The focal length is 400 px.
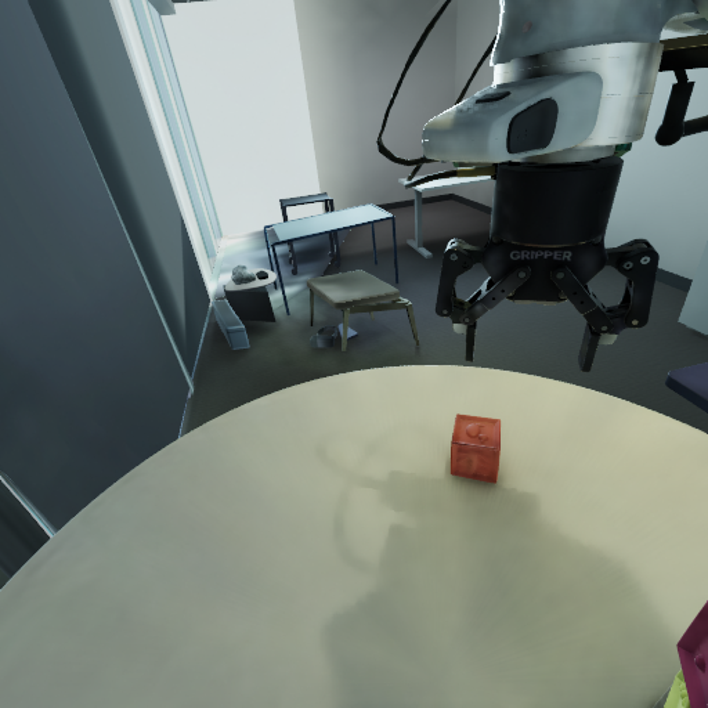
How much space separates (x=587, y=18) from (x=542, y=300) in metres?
0.17

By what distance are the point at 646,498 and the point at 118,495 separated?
0.64 metres

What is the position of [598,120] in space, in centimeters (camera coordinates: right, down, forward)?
(13.1, -12.5, 21.3)

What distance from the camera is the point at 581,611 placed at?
0.35 meters

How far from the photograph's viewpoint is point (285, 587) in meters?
0.40

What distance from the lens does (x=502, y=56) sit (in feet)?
0.74

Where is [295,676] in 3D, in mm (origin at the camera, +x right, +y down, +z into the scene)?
(-49, 272, 333)

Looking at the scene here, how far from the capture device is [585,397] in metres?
0.59

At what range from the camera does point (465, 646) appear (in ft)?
1.11

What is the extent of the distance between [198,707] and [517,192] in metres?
0.46

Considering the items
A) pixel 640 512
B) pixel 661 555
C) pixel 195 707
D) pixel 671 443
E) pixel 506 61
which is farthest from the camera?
pixel 671 443

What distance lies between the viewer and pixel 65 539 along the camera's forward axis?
47.1 centimetres

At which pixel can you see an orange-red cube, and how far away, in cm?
(476,441), 46.8 cm

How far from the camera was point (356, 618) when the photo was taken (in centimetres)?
36.6

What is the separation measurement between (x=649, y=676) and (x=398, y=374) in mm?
464

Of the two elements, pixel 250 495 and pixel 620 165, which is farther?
pixel 250 495

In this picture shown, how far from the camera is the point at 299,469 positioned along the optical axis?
528 millimetres

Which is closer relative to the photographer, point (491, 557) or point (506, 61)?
point (506, 61)
